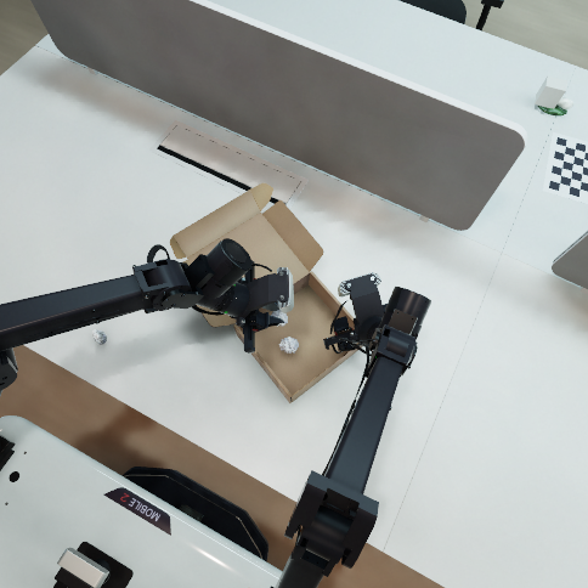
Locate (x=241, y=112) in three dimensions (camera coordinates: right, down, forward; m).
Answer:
(-0.126, -0.435, 1.089)

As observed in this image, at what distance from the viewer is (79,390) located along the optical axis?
1657mm

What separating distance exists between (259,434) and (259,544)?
0.69 m

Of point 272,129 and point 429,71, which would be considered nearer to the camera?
point 272,129

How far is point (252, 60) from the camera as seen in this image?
93.2 centimetres

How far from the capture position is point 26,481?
0.84 m

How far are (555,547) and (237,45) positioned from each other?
1142 mm

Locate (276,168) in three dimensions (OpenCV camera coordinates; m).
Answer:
(-0.044, -0.319, 1.147)

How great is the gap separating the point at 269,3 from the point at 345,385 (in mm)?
1211

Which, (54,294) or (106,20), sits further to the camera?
(106,20)

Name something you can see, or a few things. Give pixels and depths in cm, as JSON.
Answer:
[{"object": "hatch cover", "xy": [209, 156], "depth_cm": 116.0}]

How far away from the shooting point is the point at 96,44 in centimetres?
115.2

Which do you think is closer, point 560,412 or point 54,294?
point 54,294

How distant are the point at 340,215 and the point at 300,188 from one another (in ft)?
0.41

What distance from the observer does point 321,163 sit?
3.601ft

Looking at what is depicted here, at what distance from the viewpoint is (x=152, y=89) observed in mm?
1192

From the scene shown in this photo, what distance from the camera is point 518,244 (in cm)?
106.3

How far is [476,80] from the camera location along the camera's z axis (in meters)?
1.29
